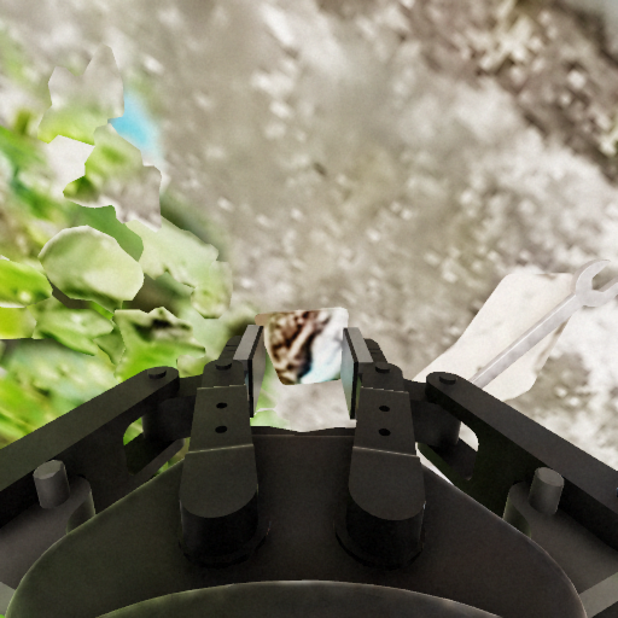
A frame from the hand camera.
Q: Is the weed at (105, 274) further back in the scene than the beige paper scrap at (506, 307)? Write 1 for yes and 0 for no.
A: 0
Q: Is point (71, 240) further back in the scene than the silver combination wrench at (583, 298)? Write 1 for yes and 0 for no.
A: 0
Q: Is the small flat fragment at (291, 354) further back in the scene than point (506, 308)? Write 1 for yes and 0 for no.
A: 0
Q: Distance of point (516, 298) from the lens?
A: 18.1 cm
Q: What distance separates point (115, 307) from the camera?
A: 16.0 cm
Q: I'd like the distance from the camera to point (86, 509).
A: 7.3 cm
